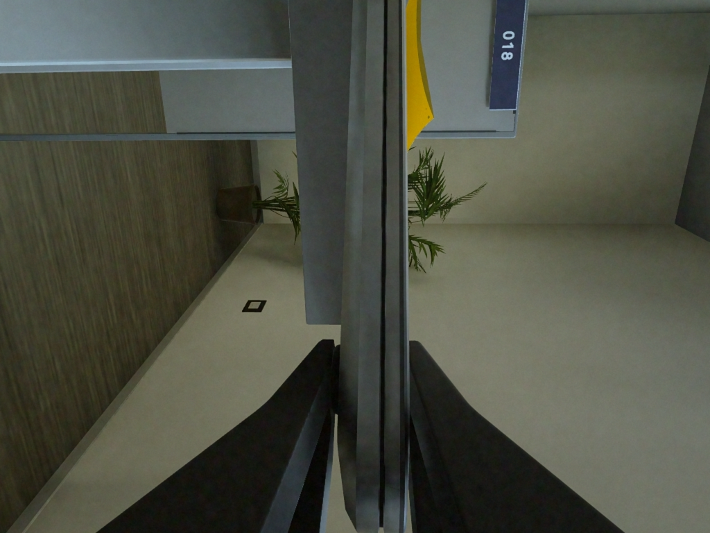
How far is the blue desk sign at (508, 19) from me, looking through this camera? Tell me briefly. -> Approximately 0.916 m.
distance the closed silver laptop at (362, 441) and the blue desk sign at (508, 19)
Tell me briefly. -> approx 0.996 m
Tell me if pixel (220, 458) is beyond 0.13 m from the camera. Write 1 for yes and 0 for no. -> 0
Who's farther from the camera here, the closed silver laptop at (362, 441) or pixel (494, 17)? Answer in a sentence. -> Pixel (494, 17) lies farther out.
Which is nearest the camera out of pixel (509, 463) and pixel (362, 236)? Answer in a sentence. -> That would be pixel (509, 463).
